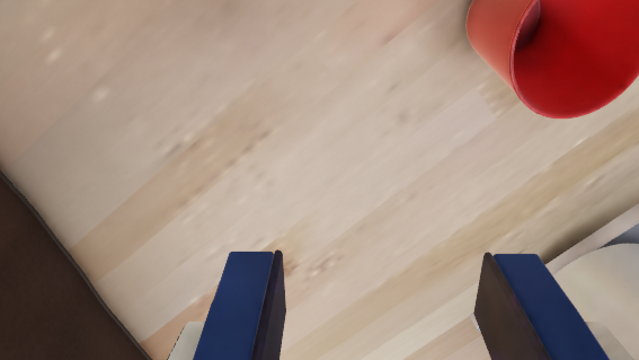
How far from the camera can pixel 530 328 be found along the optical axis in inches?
2.95

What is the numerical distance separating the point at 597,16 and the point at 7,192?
374 millimetres

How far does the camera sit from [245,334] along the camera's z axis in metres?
0.075

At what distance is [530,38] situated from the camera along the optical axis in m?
0.276

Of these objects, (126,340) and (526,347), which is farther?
(126,340)

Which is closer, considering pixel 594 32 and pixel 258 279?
pixel 258 279

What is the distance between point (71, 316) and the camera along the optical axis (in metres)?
0.305

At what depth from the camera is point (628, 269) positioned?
0.335 m

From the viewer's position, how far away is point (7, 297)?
0.256m

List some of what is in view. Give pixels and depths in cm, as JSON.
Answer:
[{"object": "red cup", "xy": [529, 28], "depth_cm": 27.3}]

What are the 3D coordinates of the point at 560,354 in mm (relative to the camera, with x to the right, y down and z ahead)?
(40, 28, 70)

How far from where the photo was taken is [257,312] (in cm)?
8.0

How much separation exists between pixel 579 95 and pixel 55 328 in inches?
13.73

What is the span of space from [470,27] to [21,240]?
0.313 m

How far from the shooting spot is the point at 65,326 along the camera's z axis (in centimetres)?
29.6

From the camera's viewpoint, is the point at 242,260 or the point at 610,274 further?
the point at 610,274

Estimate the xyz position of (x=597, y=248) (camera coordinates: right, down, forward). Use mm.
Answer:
(243, 60, 365)

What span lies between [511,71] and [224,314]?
0.183 m
